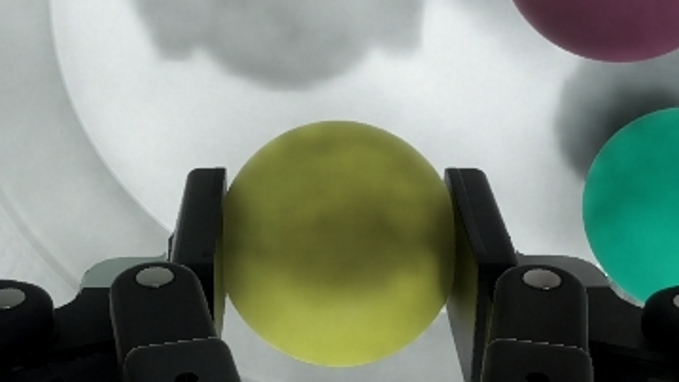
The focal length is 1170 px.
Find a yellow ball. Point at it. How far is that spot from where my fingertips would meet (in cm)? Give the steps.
Where the fingertips would meet: pixel (336, 220), depth ≈ 20.3 cm
Yellow ball: pixel (348, 233), depth ≈ 17.4 cm
Forward = object depth - fingertip depth = 17.4 - 20.3 = -2.9 cm
Right of the fingertips ≈ 0.1 cm
Down from the fingertips ≈ -0.2 cm
Distance = √(forward² + right² + down²) = √((-2.9)² + 0.1² + (-0.2)²) = 2.9 cm
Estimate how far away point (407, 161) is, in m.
0.184
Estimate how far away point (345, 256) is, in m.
0.173
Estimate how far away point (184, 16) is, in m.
0.226
